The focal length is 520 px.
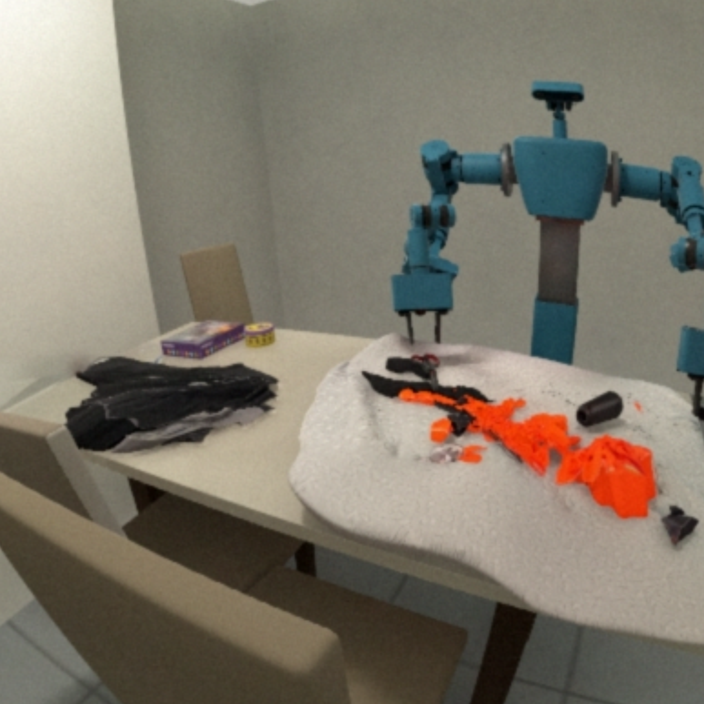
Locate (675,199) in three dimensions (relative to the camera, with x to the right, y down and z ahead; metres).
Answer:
(0.968, -0.495, 1.323)

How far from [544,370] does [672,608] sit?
784 mm

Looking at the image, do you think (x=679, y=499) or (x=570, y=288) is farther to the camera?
(x=570, y=288)

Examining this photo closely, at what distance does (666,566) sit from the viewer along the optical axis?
1.965 ft

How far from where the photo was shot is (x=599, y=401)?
97.2cm

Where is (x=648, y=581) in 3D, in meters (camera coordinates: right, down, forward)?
(0.413, 0.285, 0.577)

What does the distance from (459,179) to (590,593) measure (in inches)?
52.41

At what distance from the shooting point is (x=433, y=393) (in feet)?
3.54

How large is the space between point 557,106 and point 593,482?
3.854ft

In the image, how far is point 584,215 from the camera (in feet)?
4.63

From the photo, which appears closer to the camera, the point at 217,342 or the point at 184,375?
the point at 184,375

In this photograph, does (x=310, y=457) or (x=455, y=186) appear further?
(x=455, y=186)

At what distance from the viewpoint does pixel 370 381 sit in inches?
43.66

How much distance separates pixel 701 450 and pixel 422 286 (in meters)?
0.72

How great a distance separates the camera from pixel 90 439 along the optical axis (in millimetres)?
993

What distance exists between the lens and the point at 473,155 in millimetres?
1548

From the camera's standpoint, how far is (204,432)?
1025 millimetres
